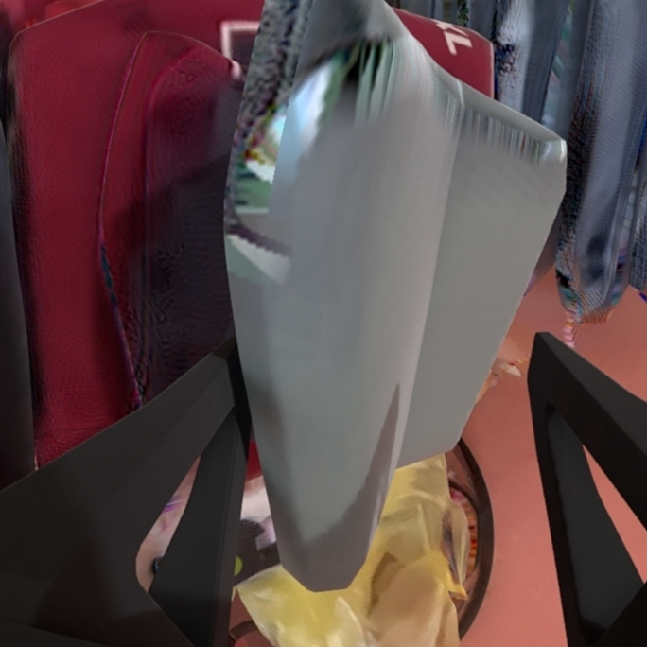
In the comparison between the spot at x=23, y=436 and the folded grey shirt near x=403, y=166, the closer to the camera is the folded grey shirt near x=403, y=166.
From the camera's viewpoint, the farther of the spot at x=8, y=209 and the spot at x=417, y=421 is the spot at x=417, y=421.
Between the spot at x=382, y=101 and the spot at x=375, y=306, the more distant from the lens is the spot at x=375, y=306.
